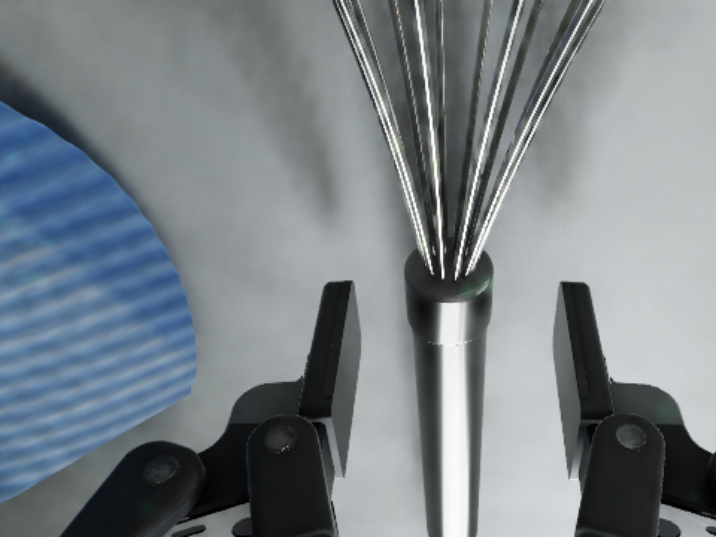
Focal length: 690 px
**Question:** How far are you from the spot at (115, 75)? Measure from the fingertips. In cm, please. A rough figure will do.
**Answer:** 8

**Question:** which way to nudge the arm for the spot at (66, 200), left or right
**Answer:** left

**Question:** Estimate the distance from the fingertips to the spot at (387, 264). In cm, please. A rough figure will do.
**Answer:** 2

